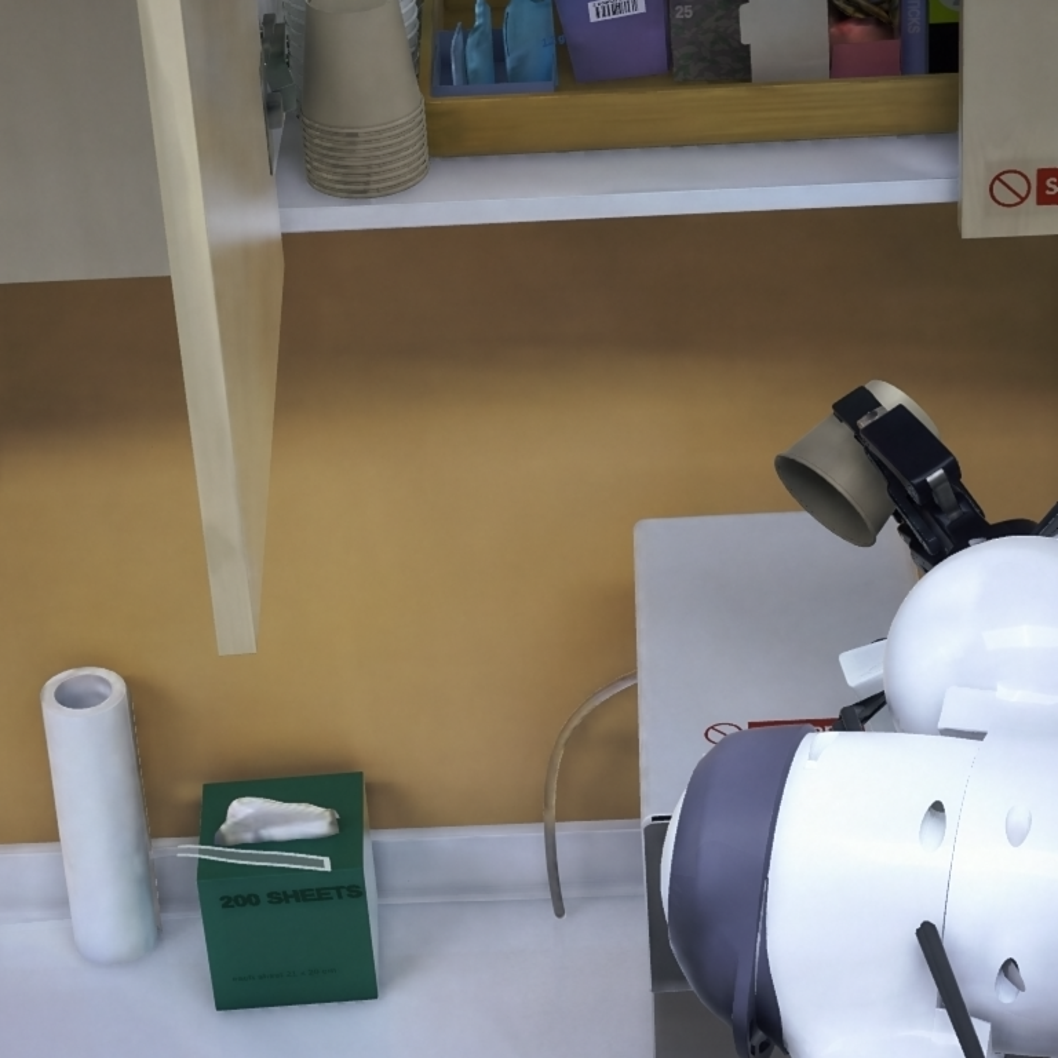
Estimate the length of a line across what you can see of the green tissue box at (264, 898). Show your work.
Physical size ≈ 16.2 cm
Endpoints: (255, 779), (273, 1006)
Size in pixels = √((273 − 255)² + (1006 − 779)²) = 228 px
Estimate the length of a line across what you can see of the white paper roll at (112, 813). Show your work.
Physical size ≈ 6.6 cm
Endpoints: (58, 821), (147, 809)
Size in pixels = √((147 − 58)² + (821 − 809)²) = 90 px
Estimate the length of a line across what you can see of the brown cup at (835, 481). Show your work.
Physical size ≈ 6.6 cm
Endpoints: (801, 437), (877, 535)
Size in pixels = √((877 − 801)² + (535 − 437)²) = 124 px
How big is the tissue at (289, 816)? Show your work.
Physical size ≈ 8.0 cm
Endpoints: (223, 822), (337, 813)
Size in pixels = √((337 − 223)² + (822 − 813)²) = 114 px
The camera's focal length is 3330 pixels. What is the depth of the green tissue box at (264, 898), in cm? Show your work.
Distance = focal length × physical size / size in pixels = 3330 × 16.2 / 228 = 236.6 cm
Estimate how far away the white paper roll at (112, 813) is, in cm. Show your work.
Distance = focal length × physical size / size in pixels = 3330 × 6.6 / 90 = 244.2 cm
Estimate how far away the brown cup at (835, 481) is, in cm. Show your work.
Distance = focal length × physical size / size in pixels = 3330 × 6.6 / 124 = 177.2 cm
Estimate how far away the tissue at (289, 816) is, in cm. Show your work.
Distance = focal length × physical size / size in pixels = 3330 × 8.0 / 114 = 233.7 cm
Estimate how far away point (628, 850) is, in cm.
243.5
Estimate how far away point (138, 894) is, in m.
2.395
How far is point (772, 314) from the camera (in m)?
2.222
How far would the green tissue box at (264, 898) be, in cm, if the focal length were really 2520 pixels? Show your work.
Distance = focal length × physical size / size in pixels = 2520 × 16.2 / 228 = 179.1 cm
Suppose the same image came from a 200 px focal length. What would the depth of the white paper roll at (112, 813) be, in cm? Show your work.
Distance = focal length × physical size / size in pixels = 200 × 6.6 / 90 = 14.7 cm
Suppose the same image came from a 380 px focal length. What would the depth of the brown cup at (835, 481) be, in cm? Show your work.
Distance = focal length × physical size / size in pixels = 380 × 6.6 / 124 = 20.2 cm
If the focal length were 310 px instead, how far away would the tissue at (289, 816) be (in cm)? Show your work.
Distance = focal length × physical size / size in pixels = 310 × 8.0 / 114 = 21.8 cm
